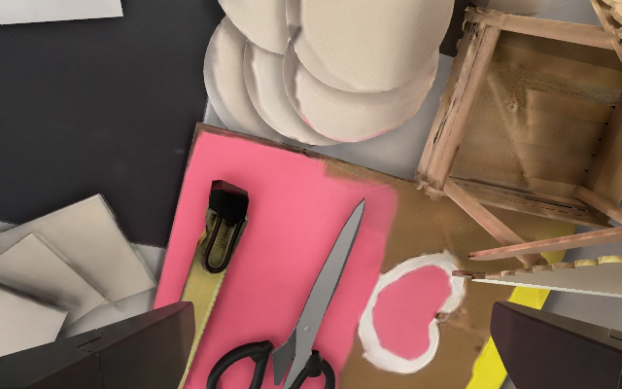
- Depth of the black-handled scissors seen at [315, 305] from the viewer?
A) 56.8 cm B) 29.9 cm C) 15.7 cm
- B)
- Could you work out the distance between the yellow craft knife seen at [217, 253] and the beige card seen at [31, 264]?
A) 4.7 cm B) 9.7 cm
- B)
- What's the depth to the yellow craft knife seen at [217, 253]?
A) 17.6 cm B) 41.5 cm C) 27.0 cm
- C)
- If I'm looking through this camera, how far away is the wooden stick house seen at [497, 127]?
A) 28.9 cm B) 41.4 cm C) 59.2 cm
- A)
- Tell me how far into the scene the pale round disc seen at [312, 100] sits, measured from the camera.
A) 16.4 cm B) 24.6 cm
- B)
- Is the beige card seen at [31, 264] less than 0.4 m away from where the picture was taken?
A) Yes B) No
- A)
